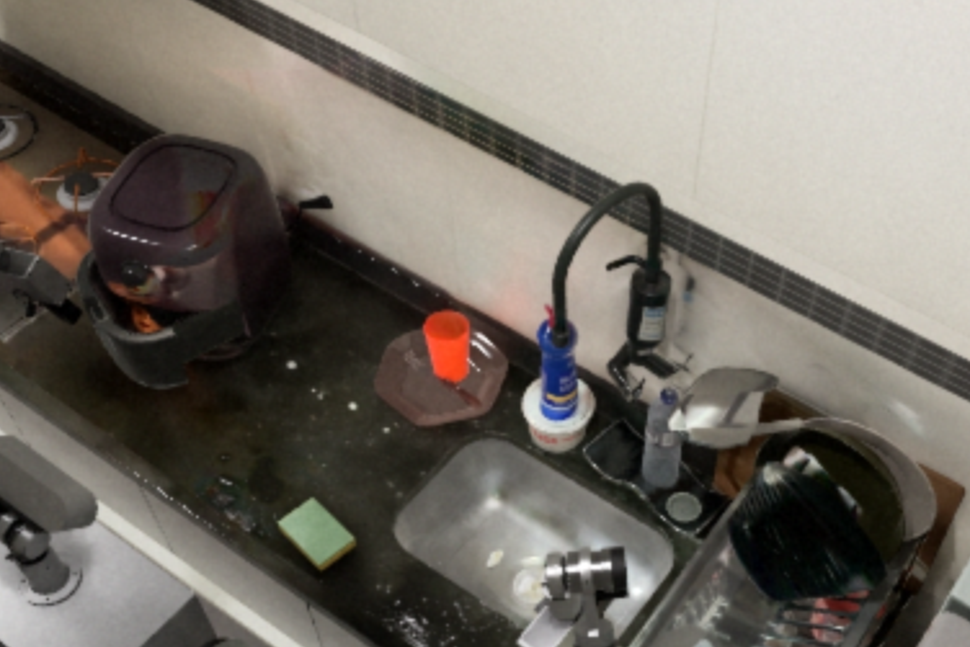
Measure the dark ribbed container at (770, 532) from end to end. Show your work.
Physical span ≈ 18.7 cm
Edge pixels: (750, 484), (839, 595)
Apparent span = √((839 − 750)² + (595 − 484)²) = 142 px
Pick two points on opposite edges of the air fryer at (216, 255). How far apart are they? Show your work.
Physical span ≈ 35.3 cm
Edge pixels: (98, 193), (285, 292)
Apparent span = √((285 − 98)² + (292 − 193)²) = 212 px
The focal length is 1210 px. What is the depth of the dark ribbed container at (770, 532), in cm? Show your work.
Distance = focal length × physical span ÷ apparent span = 1210 × 18.7 ÷ 142 = 159.3 cm
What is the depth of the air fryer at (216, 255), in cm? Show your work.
Distance = focal length × physical span ÷ apparent span = 1210 × 35.3 ÷ 212 = 201.5 cm
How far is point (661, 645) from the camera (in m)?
1.617
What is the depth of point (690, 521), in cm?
197.8
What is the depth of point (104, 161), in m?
2.409
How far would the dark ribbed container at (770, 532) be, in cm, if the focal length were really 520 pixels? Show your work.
Distance = focal length × physical span ÷ apparent span = 520 × 18.7 ÷ 142 = 68.5 cm
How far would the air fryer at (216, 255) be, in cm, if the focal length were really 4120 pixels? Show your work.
Distance = focal length × physical span ÷ apparent span = 4120 × 35.3 ÷ 212 = 686.0 cm
